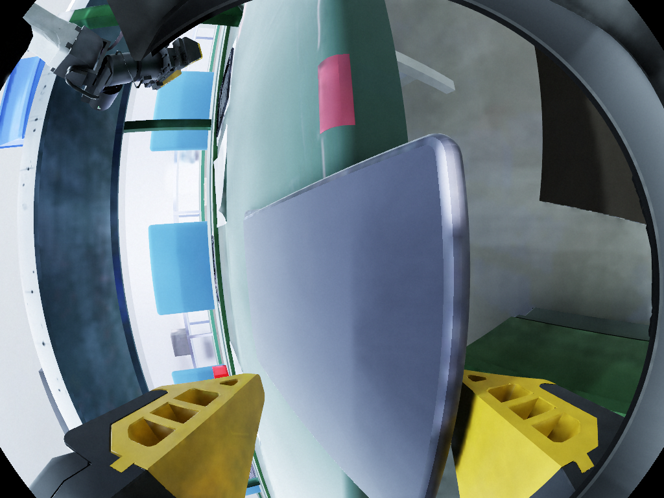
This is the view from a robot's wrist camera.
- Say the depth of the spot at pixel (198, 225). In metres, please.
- It's roughly 1.477 metres from the lens.
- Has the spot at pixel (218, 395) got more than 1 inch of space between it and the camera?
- Yes
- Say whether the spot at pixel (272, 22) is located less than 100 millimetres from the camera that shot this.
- No
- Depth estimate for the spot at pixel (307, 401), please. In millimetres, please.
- About 143 millimetres.
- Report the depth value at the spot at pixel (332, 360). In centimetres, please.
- That's 11.1 centimetres.
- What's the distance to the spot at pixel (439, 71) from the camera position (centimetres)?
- Somewhere near 78.1 centimetres.
